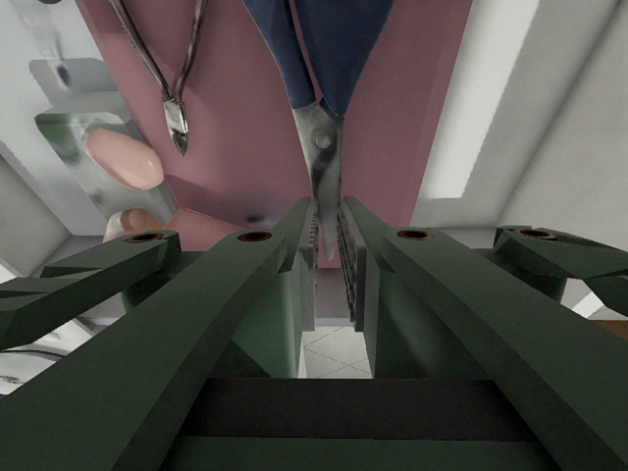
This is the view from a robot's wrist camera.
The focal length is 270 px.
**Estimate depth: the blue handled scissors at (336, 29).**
3.0 in

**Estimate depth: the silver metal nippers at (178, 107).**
4.9 in

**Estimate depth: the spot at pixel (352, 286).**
2.6 in

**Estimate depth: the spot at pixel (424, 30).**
4.2 in

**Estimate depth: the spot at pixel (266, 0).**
2.9 in

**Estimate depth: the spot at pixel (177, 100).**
4.8 in

